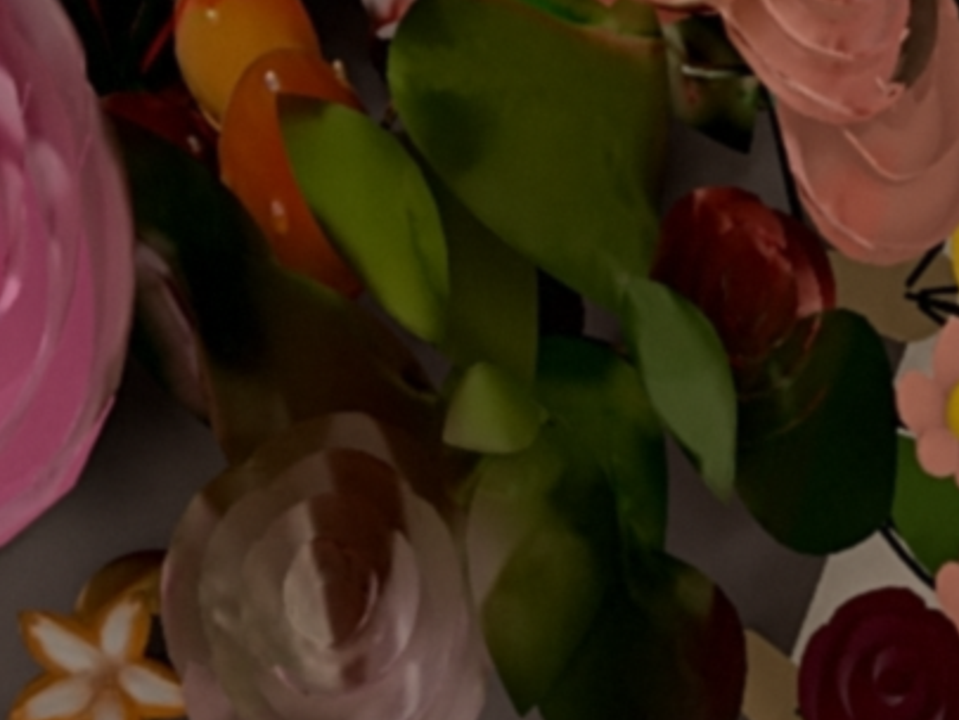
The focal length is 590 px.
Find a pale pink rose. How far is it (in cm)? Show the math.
Pixel: (318, 602)
Opposite edges: (171, 545), (454, 497)
Size in the image = sqrt((454 - 171)^2 + (545 - 497)^2) = 287 px
True size: about 8.4 cm
Distance = focal length * true size / size in the image = 590 * 8.4 / 287 = 17.3 cm
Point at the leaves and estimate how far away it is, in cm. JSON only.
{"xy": [536, 550], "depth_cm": 17.4}
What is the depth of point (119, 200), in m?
0.12
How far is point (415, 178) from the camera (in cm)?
15.3
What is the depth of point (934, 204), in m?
0.18
